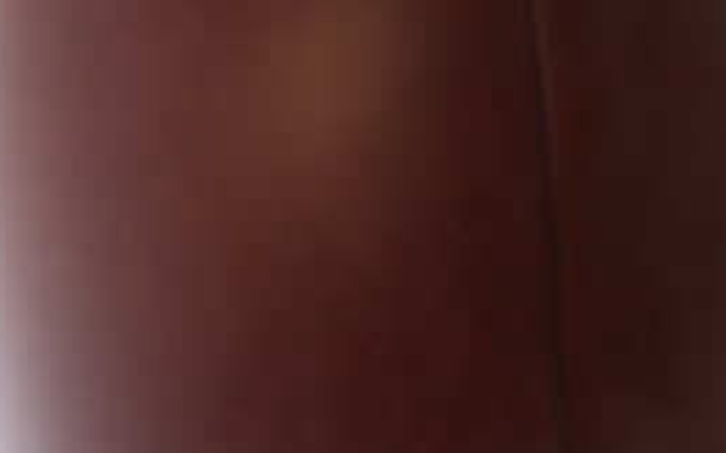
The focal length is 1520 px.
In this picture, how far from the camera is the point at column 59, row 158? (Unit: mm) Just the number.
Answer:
165
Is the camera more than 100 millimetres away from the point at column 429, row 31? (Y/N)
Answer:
Y
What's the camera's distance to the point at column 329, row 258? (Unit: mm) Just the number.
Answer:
154
